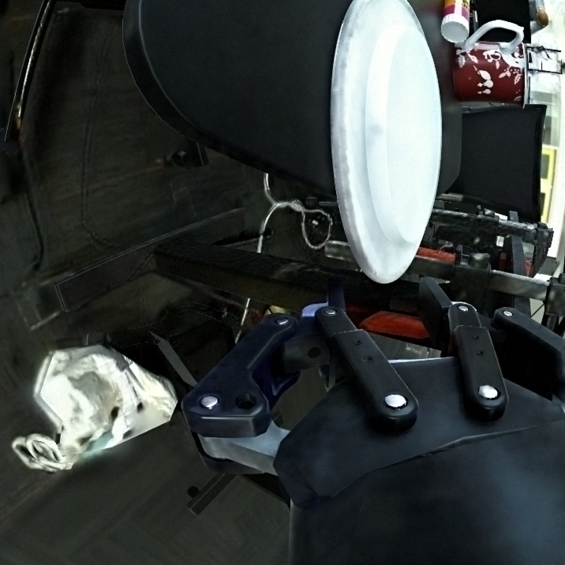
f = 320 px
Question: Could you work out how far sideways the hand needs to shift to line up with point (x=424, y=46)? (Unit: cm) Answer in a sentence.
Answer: The horizontal offset in the image from the tool tip to point (x=424, y=46) is 3.5 cm right.

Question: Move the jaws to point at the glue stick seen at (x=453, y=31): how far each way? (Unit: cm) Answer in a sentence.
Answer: The sideways and vertical offset from the gripper's axis to the glue stick seen at (x=453, y=31) is 10.9 cm right and 22.1 cm up.

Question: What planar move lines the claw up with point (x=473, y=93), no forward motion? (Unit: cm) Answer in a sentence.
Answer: To point right at point (x=473, y=93), I need to shift 16.3 cm right and 16.7 cm up.

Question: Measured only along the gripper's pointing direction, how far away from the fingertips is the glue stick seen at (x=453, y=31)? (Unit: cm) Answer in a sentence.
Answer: In the gripper's forward direction, the gap from the tips to the glue stick seen at (x=453, y=31) measures 17.3 cm.

